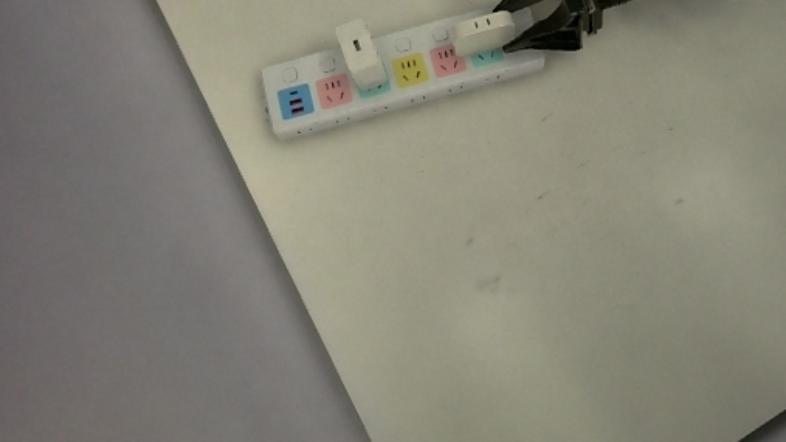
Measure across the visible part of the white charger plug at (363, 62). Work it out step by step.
Real size ≈ 7.7 cm
Opposite edges: (348, 21), (373, 88)
Size in the image = √((373 − 348)² + (88 − 21)²) = 72 px
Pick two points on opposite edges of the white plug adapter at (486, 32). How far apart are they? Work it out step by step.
Real size ≈ 6.5 cm
Opposite edges: (453, 42), (514, 25)
Size in the image = √((514 − 453)² + (42 − 25)²) = 63 px
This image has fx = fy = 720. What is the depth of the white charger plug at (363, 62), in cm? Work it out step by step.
Distance = focal length × real size ÷ size in the image = 720 × 7.7 ÷ 72 = 77.0 cm
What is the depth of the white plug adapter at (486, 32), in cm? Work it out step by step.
Distance = focal length × real size ÷ size in the image = 720 × 6.5 ÷ 63 = 74.3 cm
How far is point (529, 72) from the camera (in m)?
0.80
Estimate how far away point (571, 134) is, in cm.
78.6
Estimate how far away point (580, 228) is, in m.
0.76
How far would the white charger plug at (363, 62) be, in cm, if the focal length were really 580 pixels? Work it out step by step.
Distance = focal length × real size ÷ size in the image = 580 × 7.7 ÷ 72 = 62.0 cm
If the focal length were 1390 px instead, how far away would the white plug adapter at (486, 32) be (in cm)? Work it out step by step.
Distance = focal length × real size ÷ size in the image = 1390 × 6.5 ÷ 63 = 143.4 cm
